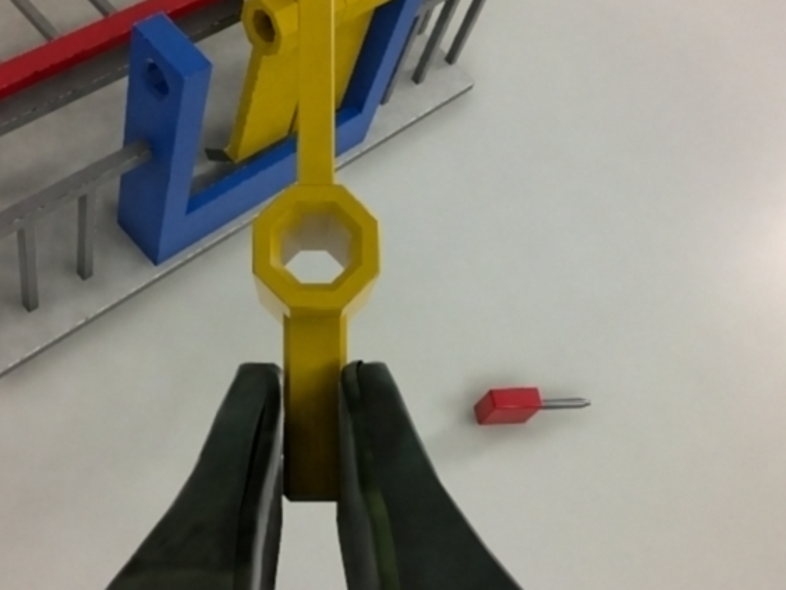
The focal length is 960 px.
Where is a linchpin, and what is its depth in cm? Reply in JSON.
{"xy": [499, 410], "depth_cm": 32.0}
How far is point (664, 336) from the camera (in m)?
0.368
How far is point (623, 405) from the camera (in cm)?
34.9
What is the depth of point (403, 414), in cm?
12.0
